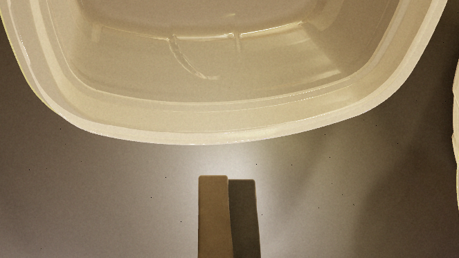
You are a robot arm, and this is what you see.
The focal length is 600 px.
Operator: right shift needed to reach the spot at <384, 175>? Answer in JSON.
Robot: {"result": true}
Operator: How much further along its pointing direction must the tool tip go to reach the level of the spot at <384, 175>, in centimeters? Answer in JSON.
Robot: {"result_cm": 17.1}
